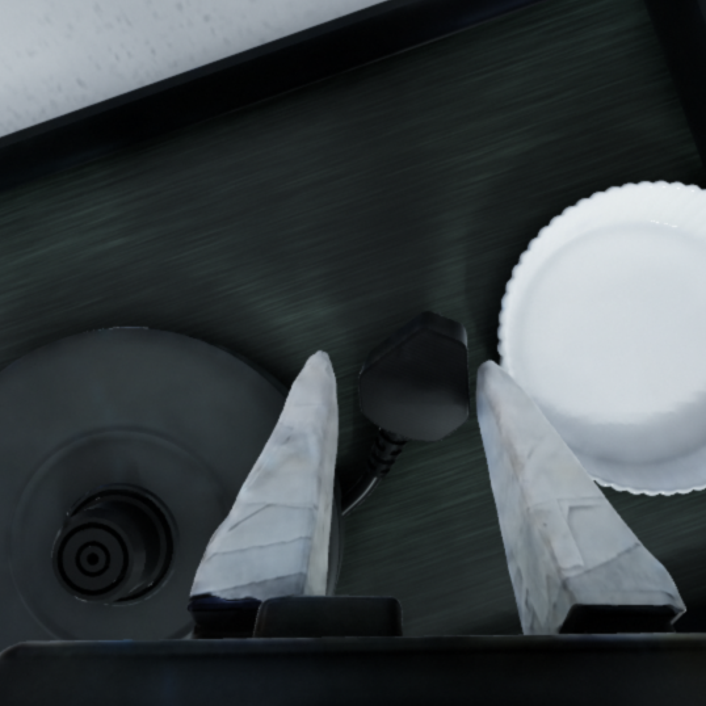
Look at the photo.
Distance, please: fingertips to the white saucer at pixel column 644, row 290. about 9.3cm
Distance, please: fingertips to point column 103, row 41. about 17.4cm
